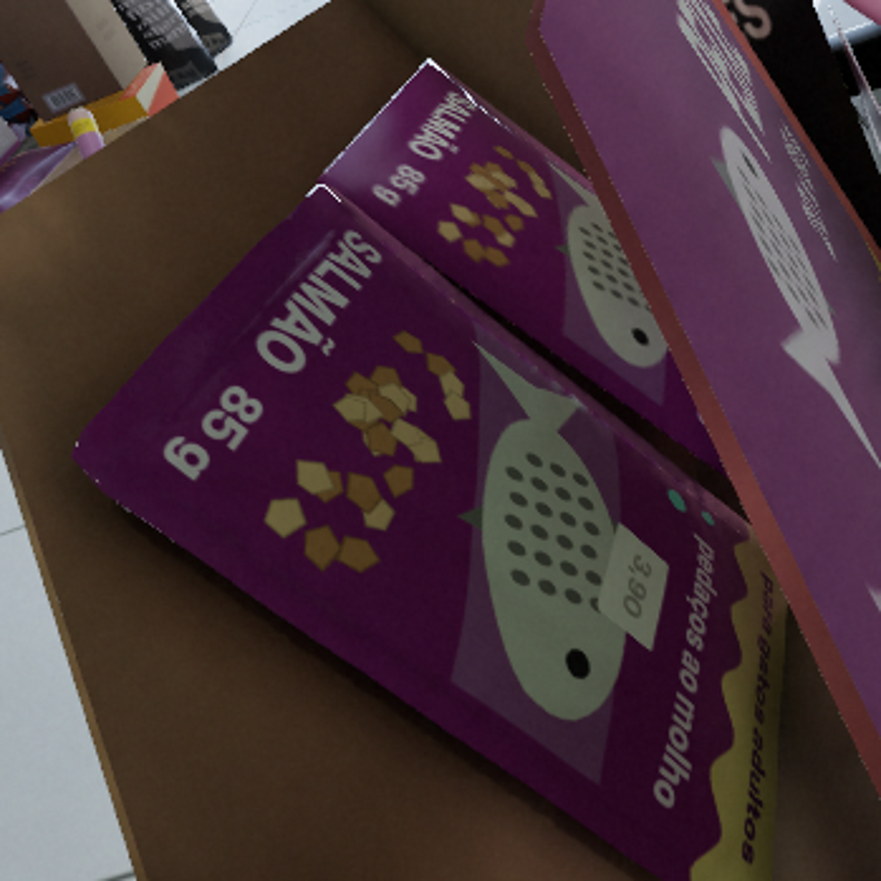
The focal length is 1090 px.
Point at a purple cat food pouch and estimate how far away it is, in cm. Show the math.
Position in the image: (382, 397)
Edge pixels: (186, 318), (777, 732)
Size in pixels = √((777 - 186)² + (732 - 318)²) = 722 px
Real size ≈ 13.7 cm
Depth = focal length · real size / size in pixels = 1090 · 13.7 / 722 = 20.7 cm
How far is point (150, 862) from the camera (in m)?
0.130
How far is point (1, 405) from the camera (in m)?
0.160
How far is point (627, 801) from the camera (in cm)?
18.2
